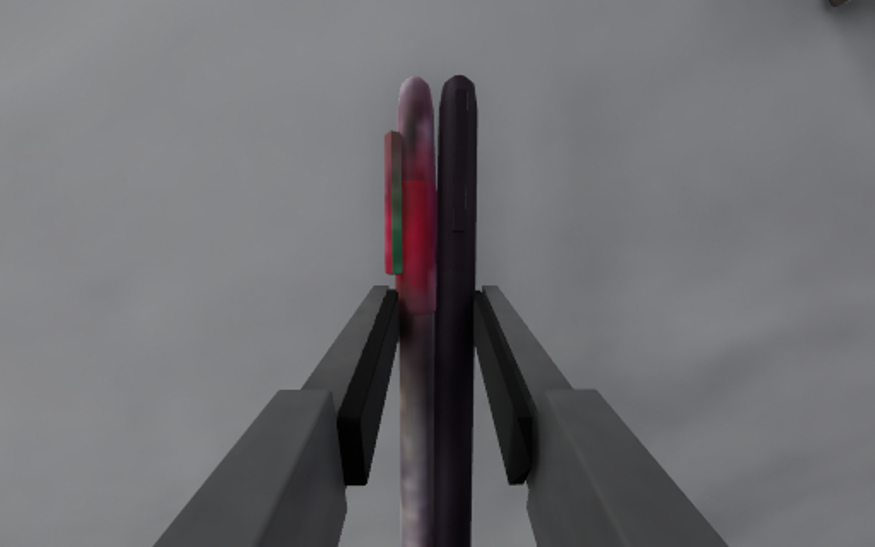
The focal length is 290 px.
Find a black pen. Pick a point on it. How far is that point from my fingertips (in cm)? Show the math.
Where the fingertips would meet: at (435, 310), depth: about 8.2 cm
Black pen: at (452, 371), depth: about 7.5 cm
Ahead = object depth - fingertip depth = 7.5 - 8.2 = -0.7 cm
Right of the fingertips: about 0.4 cm
Down from the fingertips: about 1.5 cm
Distance = sqrt(ahead^2 + right^2 + down^2) = sqrt((-0.7)^2 + 0.4^2 + 1.5^2) = 1.7 cm
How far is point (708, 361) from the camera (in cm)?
13.8
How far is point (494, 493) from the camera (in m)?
0.146
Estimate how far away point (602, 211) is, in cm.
13.0
